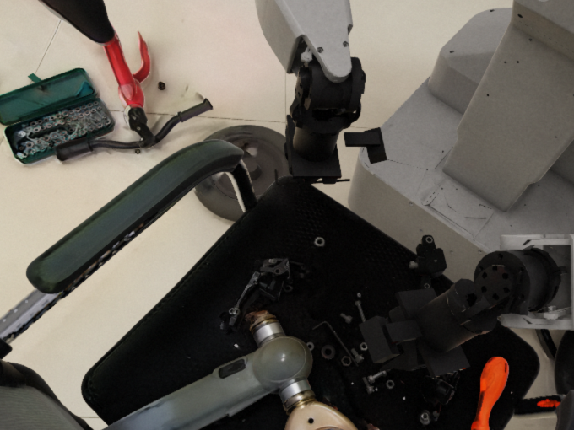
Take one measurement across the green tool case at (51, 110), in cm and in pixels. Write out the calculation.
True size ≈ 24.7 cm
Opposite edges: (4, 129), (97, 93)
Apparent size = √((97 - 4)² + (129 - 93)²) = 100 px
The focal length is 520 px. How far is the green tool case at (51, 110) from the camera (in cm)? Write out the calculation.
Distance from the camera = focal length × true size / apparent size = 520 × 24.7 / 100 = 128.4 cm
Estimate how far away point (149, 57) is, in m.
1.479
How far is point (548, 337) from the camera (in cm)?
118.9
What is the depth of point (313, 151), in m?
0.676
